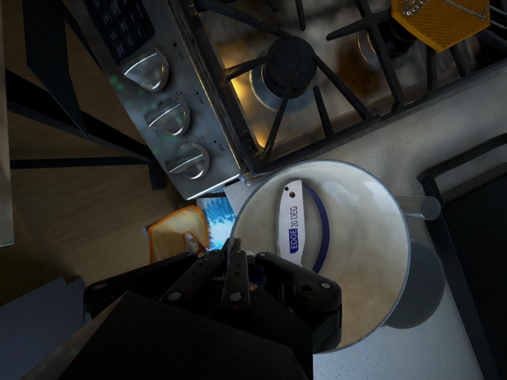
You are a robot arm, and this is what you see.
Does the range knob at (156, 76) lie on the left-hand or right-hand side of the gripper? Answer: Relative to the end effector, the range knob at (156, 76) falls on the left.
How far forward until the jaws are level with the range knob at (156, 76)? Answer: Counting only the direction the gripper points, the range knob at (156, 76) is ahead of the jaw tips by 0.054 m.
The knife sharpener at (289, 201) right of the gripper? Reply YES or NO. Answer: YES
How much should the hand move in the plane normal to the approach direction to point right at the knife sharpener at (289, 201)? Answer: In the tool frame, pointing the fingers straight at the knife sharpener at (289, 201) calls for a shift of 0.063 m right and 0.047 m up.
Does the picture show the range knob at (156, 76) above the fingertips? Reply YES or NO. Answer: YES.
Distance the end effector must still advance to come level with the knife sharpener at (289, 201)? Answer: Along the tool axis, the knife sharpener at (289, 201) sits beyond the tool tip by 0.024 m.
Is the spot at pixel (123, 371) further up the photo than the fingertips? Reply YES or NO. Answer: NO.
